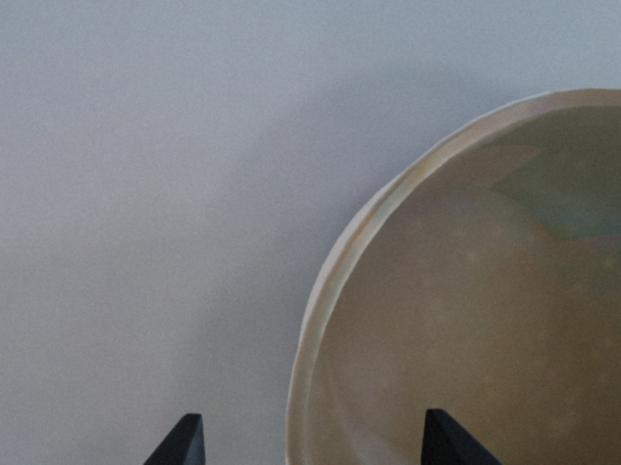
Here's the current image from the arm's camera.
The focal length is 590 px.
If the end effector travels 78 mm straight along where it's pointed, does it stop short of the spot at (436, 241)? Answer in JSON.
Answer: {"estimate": false}
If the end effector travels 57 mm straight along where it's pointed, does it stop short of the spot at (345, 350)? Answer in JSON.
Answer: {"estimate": false}
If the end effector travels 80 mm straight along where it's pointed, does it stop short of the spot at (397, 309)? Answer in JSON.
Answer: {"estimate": false}
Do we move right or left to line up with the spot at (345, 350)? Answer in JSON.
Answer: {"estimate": "right"}
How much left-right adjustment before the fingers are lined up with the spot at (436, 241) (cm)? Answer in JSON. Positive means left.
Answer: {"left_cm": -3.3}
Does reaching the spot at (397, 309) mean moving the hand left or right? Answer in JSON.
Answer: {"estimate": "right"}
